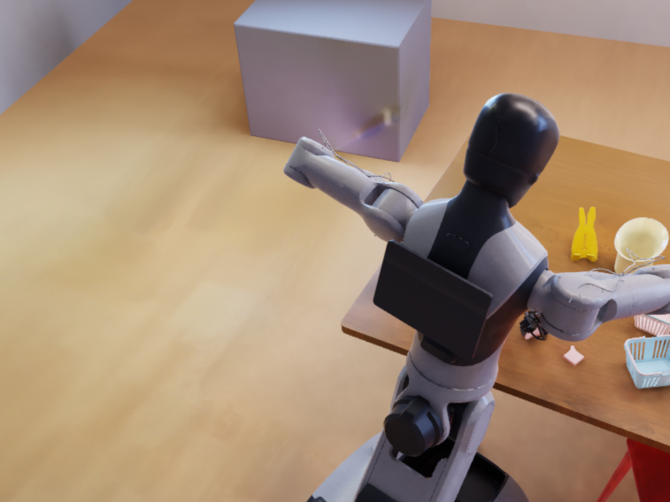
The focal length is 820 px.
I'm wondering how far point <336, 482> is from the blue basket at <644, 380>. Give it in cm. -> 95
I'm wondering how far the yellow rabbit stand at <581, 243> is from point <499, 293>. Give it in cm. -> 97
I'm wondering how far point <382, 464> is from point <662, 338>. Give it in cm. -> 85
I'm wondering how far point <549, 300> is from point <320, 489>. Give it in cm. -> 109
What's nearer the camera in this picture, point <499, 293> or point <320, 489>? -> point <499, 293>
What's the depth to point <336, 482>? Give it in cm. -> 251
